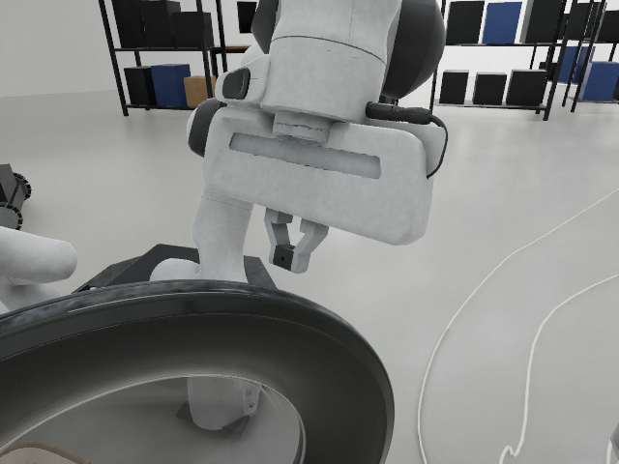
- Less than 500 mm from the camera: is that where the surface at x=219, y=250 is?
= Nope
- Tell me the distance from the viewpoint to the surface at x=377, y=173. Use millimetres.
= 263
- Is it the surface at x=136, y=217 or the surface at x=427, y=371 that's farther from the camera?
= surface at x=136, y=217
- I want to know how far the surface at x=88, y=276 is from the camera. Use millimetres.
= 1558
